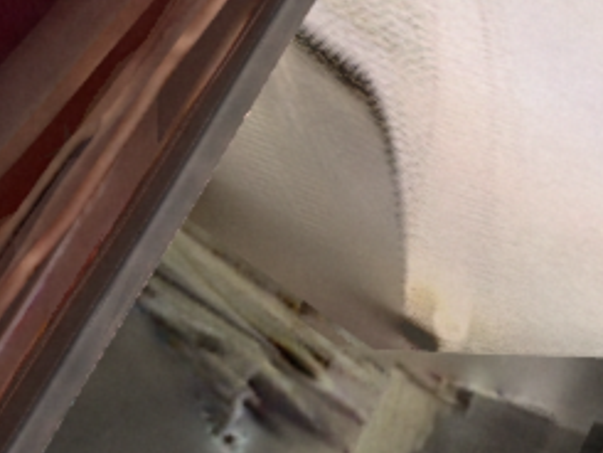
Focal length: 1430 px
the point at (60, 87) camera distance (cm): 45.9
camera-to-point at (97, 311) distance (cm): 41.6
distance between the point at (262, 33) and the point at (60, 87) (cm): 6.8
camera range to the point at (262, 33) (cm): 44.0
